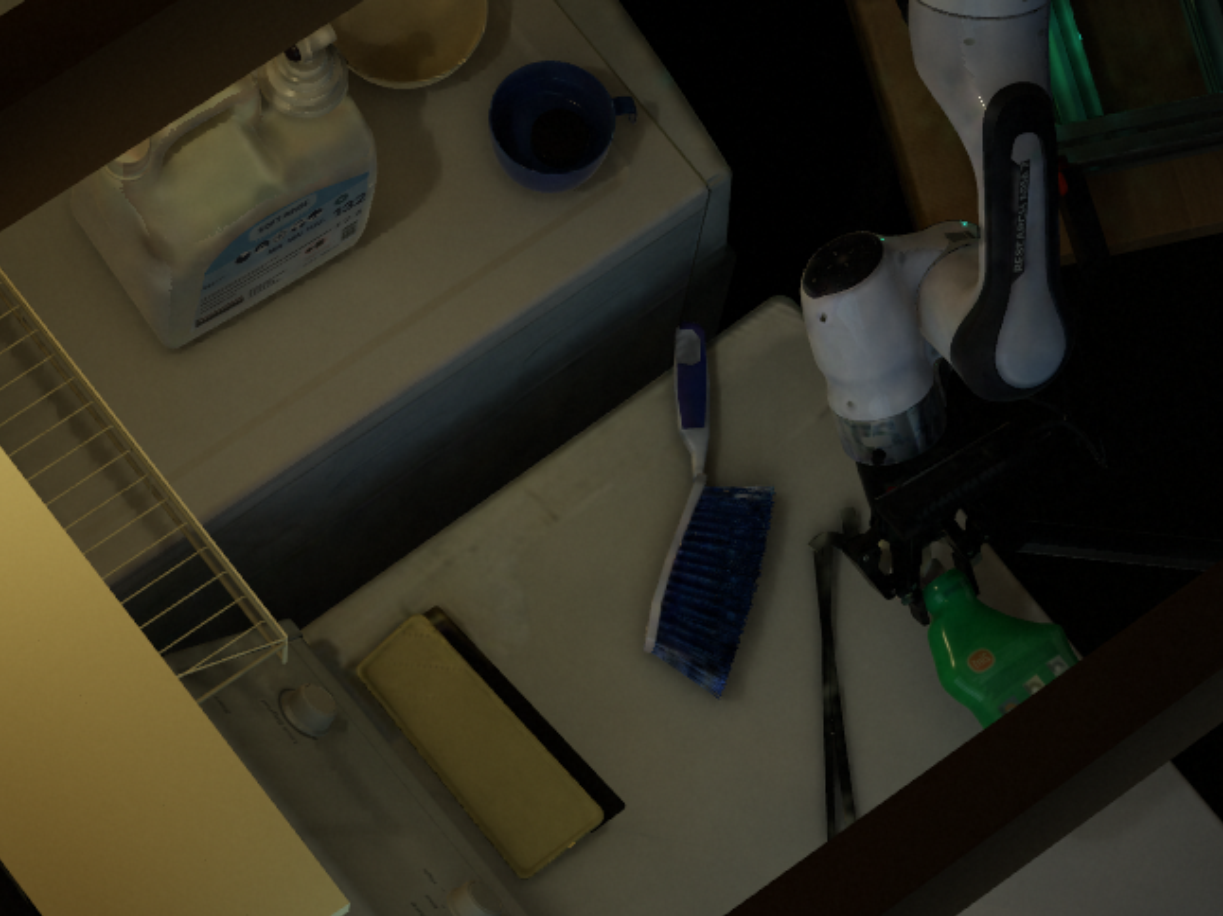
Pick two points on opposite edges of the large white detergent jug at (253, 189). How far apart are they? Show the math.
Physical span ≈ 24.3 cm
Edge pixels: (117, 276), (364, 119)
Span in pixels = √((364 − 117)² + (276 − 119)²) = 293 px
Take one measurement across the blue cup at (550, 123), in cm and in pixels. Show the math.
Physical span ≈ 11.1 cm
Edge pixels: (509, 175), (591, 74)
Span in pixels = √((591 − 509)² + (175 − 74)²) = 130 px
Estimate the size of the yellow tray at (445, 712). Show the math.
Physical span ≈ 23.3 cm
Edge pixels: (385, 639), (565, 850)
Span in pixels = √((565 − 385)² + (850 − 639)²) = 277 px
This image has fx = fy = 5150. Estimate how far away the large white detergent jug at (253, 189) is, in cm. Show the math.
Distance from the camera = focal length × physical span ÷ span in pixels = 5150 × 24.3 ÷ 293 = 427.1 cm
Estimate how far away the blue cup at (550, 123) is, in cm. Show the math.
Distance from the camera = focal length × physical span ÷ span in pixels = 5150 × 11.1 ÷ 130 = 439.7 cm
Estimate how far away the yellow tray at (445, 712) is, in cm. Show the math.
Distance from the camera = focal length × physical span ÷ span in pixels = 5150 × 23.3 ÷ 277 = 433.2 cm
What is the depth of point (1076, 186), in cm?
452.1
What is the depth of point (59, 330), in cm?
426.2
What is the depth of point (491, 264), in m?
4.315
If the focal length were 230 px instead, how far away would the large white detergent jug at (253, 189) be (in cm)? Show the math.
Distance from the camera = focal length × physical span ÷ span in pixels = 230 × 24.3 ÷ 293 = 19.1 cm
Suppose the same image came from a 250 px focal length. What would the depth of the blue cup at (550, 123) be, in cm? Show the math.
Distance from the camera = focal length × physical span ÷ span in pixels = 250 × 11.1 ÷ 130 = 21.3 cm
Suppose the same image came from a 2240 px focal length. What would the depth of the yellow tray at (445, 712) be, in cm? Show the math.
Distance from the camera = focal length × physical span ÷ span in pixels = 2240 × 23.3 ÷ 277 = 188.4 cm
